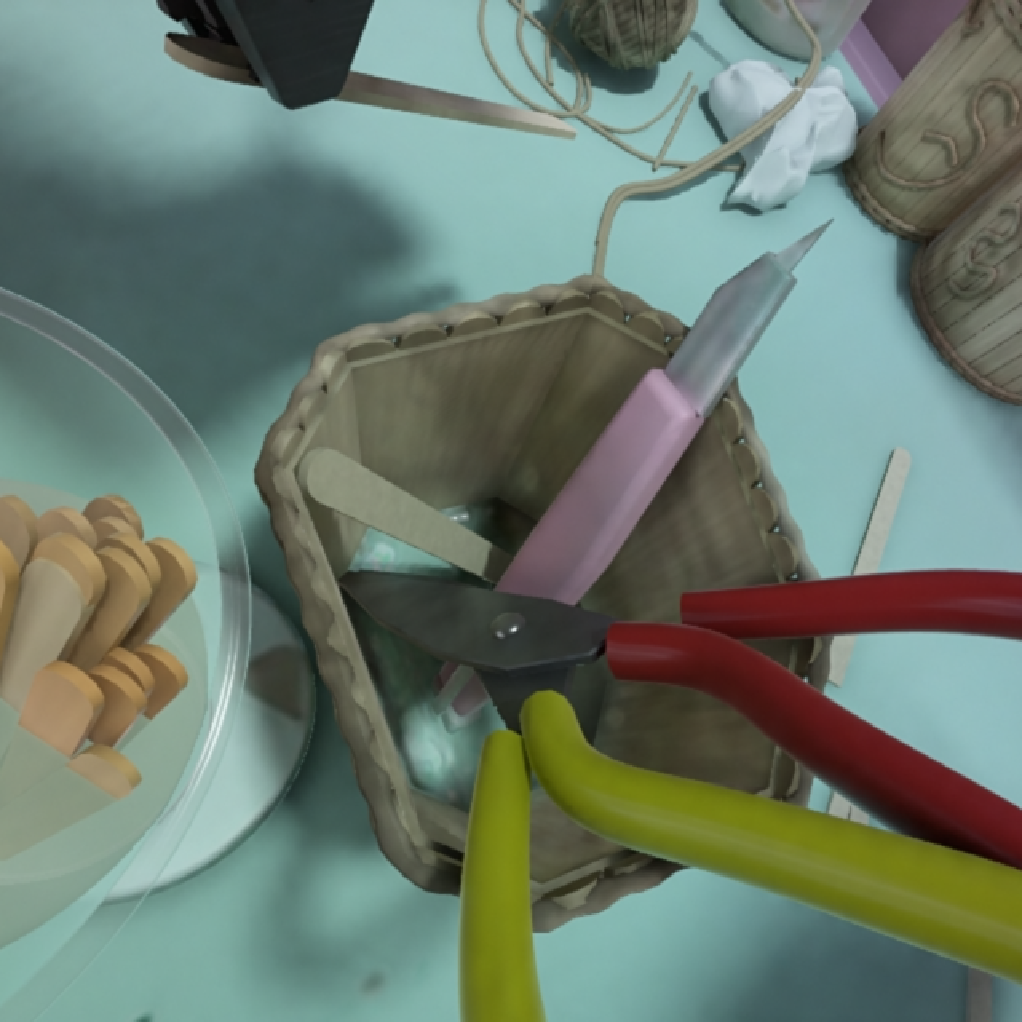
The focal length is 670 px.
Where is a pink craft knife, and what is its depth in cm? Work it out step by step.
Position in the image: (617, 455)
Edges: (636, 386), (699, 428)
Apparent span = √((699 − 636)² + (428 − 386)²) = 76 px
Real span ≈ 1.5 cm
Distance = focal length × real span ÷ apparent span = 670 × 1.5 ÷ 76 = 13.2 cm
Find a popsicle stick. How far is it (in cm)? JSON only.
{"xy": [427, 101], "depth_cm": 12.9}
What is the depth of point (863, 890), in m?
0.070
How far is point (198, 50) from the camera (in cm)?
9.1
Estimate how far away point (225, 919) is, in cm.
16.7
